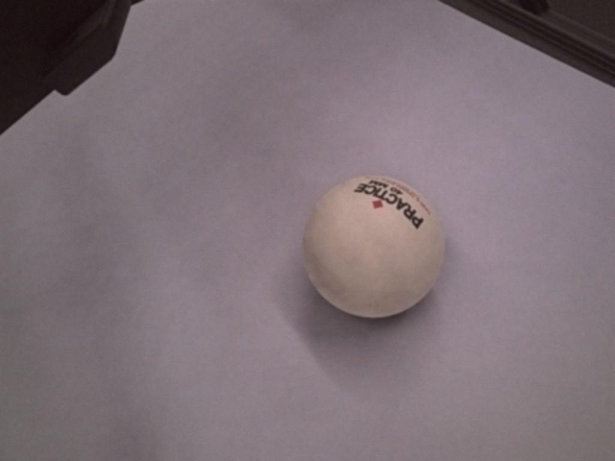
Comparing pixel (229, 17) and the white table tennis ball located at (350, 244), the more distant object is pixel (229, 17).
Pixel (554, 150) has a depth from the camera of 0.205m.
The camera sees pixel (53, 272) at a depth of 0.201m.
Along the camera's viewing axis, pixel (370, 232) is 0.143m out.
